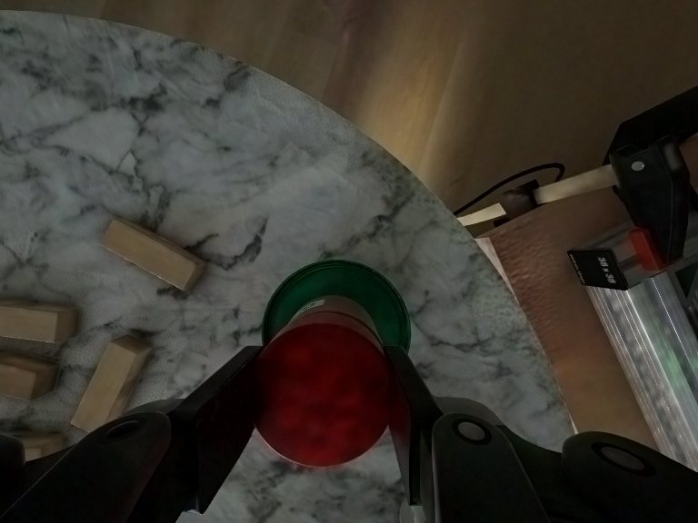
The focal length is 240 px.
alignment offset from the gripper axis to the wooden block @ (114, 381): Left 18.0 cm / down 6.0 cm.
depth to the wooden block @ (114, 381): 18.9 cm.
